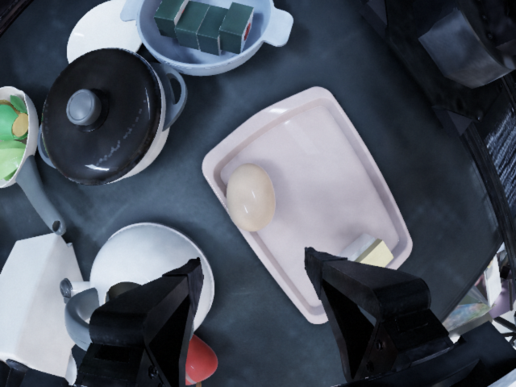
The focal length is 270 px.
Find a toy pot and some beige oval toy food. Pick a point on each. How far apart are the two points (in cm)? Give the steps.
Toy pot: at (175, 109), depth ≈ 19.5 cm
Beige oval toy food: at (255, 208), depth ≈ 21.0 cm
Difference in the image plane ≈ 10.0 cm
Depth difference = 21.0 - 19.5 = 1.5 cm
Distance = √(difference in the image plane² + depth difference²) = √(10.0² + 1.5²) = 10.1 cm
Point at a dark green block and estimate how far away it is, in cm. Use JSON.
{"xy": [167, 9], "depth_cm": 18.5}
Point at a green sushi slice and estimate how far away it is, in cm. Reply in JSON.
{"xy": [210, 31], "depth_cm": 20.0}
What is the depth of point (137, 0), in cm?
17.8
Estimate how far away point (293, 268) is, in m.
0.26
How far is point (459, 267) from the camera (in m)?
0.29
